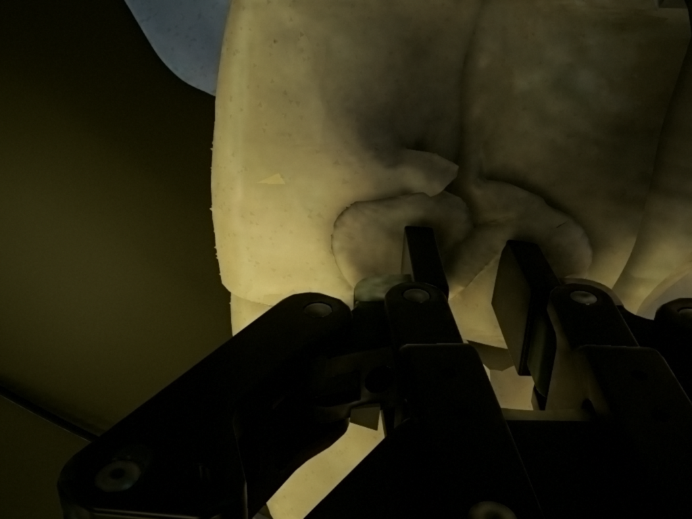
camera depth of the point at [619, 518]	3.4 in
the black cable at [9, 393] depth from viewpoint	19.6 in
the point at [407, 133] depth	6.4 in
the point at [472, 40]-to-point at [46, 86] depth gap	10.1 in
